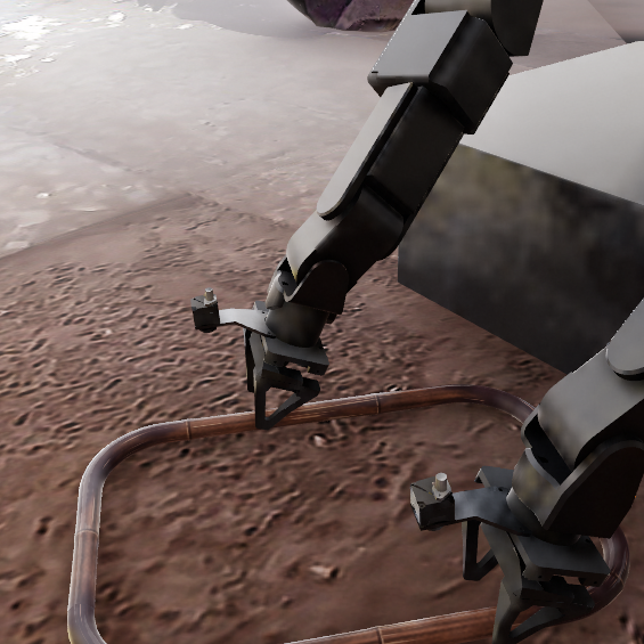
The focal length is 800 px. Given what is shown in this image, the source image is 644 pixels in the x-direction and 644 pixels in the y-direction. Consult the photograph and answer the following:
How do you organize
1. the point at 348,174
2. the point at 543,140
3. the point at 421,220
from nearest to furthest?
the point at 348,174
the point at 543,140
the point at 421,220

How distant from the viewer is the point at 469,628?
0.621m

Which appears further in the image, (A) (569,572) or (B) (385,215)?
(B) (385,215)

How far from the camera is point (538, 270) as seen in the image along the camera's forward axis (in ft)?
2.780

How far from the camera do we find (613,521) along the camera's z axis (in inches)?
21.44

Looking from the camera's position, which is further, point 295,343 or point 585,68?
point 585,68

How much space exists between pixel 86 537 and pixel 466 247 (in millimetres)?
513

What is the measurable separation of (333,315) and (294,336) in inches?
1.77

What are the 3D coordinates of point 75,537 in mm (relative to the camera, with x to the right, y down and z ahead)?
(-221, 193, 714)

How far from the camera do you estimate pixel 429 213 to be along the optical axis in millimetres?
957

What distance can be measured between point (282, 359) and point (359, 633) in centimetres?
26.2

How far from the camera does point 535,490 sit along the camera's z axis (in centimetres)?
54.7

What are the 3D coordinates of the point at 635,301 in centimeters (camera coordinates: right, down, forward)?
(29.5, -1.9, 76.2)

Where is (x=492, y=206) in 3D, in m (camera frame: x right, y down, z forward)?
(0.184, -0.124, 0.870)

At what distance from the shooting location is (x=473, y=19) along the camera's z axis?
752 millimetres

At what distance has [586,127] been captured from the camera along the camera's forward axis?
0.914m

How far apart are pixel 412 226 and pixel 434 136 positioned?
0.237m

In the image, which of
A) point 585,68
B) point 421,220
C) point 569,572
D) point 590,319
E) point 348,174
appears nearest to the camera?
point 569,572

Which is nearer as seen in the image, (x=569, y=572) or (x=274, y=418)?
(x=569, y=572)

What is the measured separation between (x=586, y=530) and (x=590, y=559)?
3.0 centimetres

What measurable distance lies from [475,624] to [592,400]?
8.38 inches

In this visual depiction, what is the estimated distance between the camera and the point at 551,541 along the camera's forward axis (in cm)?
55.9

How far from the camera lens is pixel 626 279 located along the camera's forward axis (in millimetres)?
763
